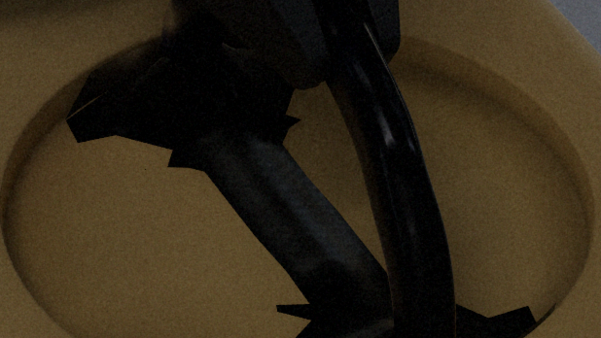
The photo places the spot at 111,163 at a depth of 53cm.
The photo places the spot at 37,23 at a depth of 55cm.
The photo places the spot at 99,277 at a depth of 51cm.
